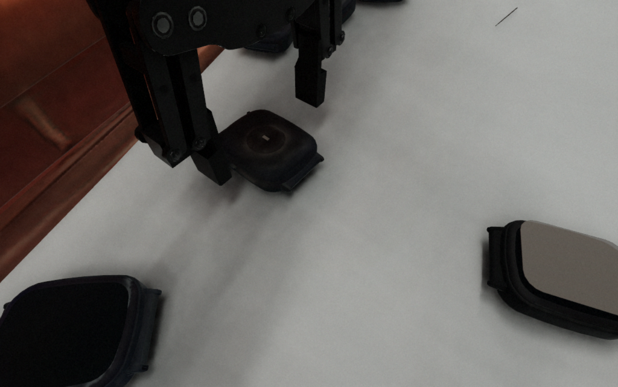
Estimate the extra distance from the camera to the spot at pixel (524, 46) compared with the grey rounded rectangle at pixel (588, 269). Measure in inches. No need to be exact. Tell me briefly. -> Around 5in, I think.
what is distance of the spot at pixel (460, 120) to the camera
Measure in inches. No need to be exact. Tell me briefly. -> I'd say 8in.
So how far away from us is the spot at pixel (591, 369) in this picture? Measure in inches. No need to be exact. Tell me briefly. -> Approximately 4in.
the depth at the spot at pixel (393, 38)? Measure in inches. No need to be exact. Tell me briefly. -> That's 10in.
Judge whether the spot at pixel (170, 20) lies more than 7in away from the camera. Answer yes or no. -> no
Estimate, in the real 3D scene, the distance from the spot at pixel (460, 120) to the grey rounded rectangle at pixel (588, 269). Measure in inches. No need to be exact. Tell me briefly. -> I get 4in.
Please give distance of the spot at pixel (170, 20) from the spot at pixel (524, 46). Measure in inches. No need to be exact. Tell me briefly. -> Around 11in, point to point.
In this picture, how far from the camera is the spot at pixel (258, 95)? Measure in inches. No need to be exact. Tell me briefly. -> The camera is 8in from the spot at pixel (258, 95).
